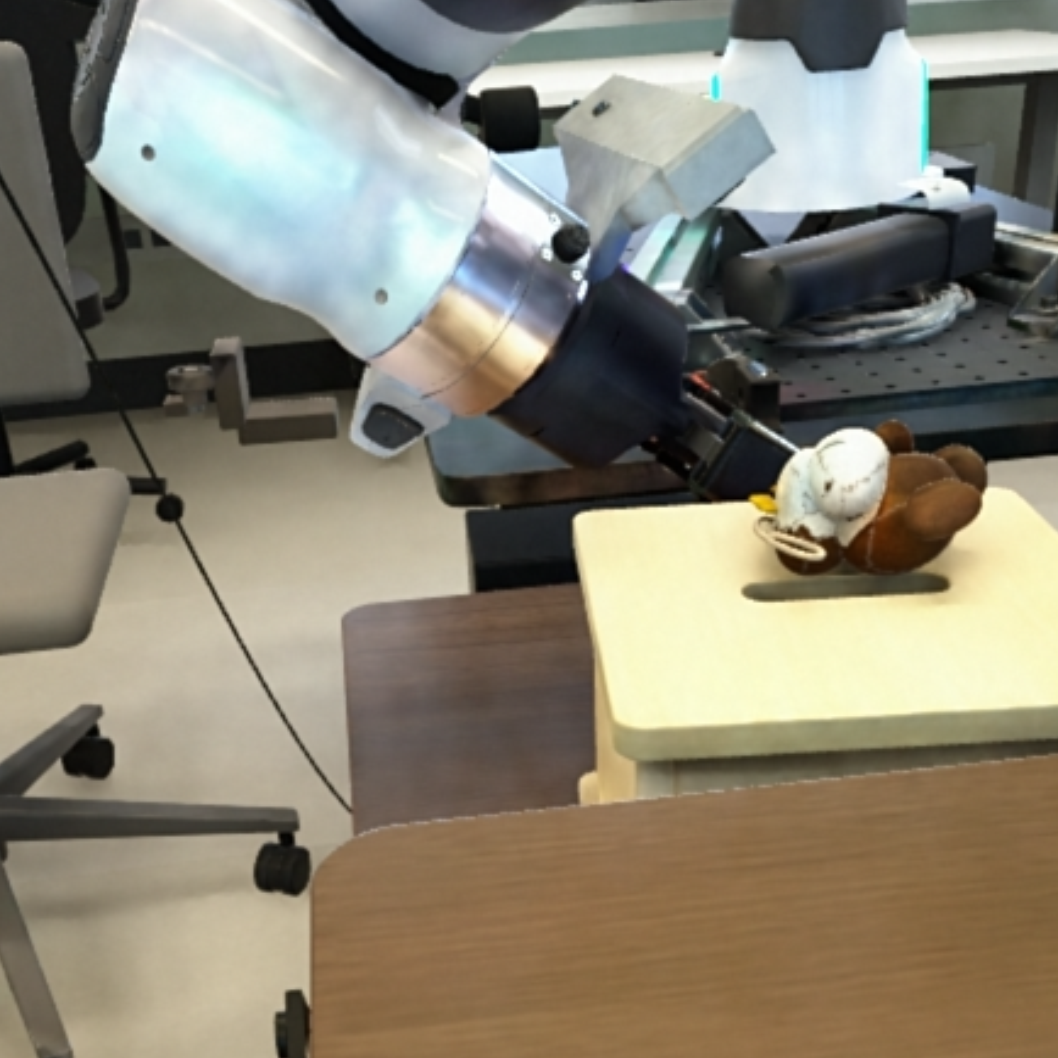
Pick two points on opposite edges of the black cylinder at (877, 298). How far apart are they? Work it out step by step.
Physical size ≈ 7.9 cm
Opposite edges: (846, 229), (897, 343)
Apparent size = √((897 - 846)² + (343 - 229)²) = 125 px
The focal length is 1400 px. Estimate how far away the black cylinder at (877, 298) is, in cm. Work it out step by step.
Depth = focal length × physical size / apparent size = 1400 × 7.9 / 125 = 88.5 cm
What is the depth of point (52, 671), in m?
2.33
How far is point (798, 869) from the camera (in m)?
0.26
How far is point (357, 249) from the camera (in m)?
0.47
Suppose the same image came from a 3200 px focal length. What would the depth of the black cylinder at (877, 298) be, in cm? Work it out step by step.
Depth = focal length × physical size / apparent size = 3200 × 7.9 / 125 = 202.2 cm
